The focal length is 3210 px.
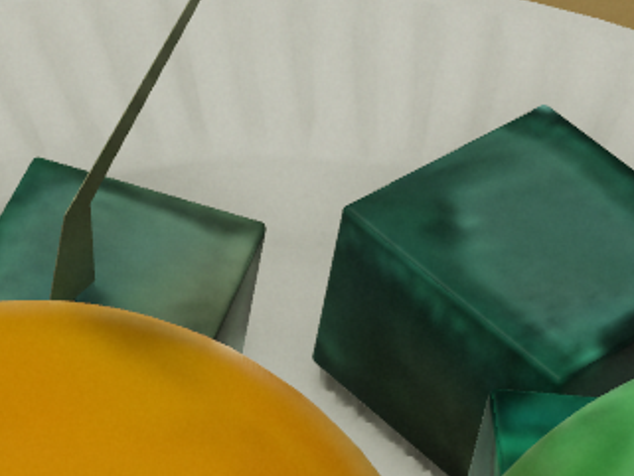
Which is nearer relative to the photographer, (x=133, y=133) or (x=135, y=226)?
(x=135, y=226)

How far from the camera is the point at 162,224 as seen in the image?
38.6cm

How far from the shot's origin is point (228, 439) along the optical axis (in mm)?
281

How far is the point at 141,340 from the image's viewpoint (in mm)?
291

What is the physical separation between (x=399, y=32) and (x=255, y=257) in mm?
67

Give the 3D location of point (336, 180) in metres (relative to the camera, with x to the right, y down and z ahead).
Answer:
(0.003, -0.008, 0.431)

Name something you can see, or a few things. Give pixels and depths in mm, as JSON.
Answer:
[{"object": "green block", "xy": [60, 243], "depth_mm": 362}]

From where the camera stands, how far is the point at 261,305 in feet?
1.377

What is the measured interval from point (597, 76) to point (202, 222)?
3.14 inches

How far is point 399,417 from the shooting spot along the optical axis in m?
0.399

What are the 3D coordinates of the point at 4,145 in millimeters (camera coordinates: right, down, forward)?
(-41, -12, 418)

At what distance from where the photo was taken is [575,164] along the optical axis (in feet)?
1.327

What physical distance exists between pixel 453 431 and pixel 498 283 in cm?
2.0

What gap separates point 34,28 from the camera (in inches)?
16.93

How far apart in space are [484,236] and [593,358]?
0.075ft

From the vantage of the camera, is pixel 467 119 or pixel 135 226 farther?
pixel 467 119

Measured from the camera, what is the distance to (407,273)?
15.24 inches
